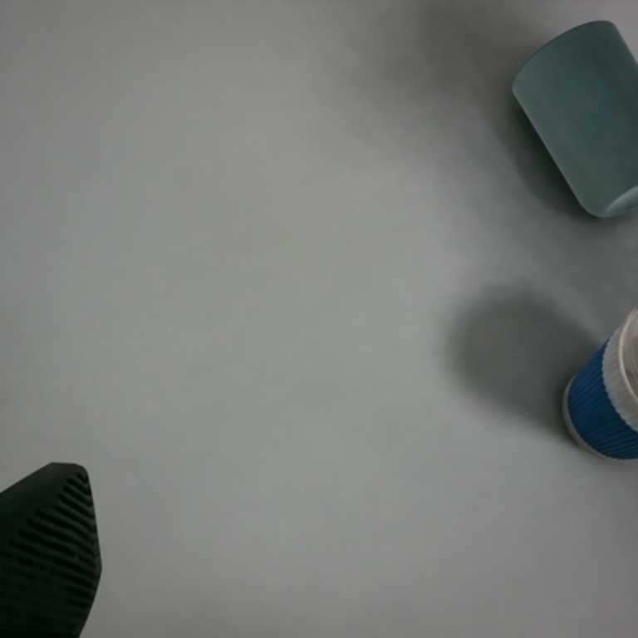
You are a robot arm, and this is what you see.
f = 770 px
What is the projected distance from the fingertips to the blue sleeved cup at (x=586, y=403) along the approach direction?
Approx. 27.5 cm
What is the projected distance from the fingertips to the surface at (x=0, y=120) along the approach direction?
Approx. 37.0 cm
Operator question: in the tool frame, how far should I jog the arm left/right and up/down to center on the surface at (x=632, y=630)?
Right by 13.0 cm, down by 22.7 cm
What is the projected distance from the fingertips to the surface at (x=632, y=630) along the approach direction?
Approx. 23.3 cm
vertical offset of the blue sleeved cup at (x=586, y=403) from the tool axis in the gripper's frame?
Down by 11.7 cm
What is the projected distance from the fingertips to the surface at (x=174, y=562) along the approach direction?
Approx. 21.5 cm
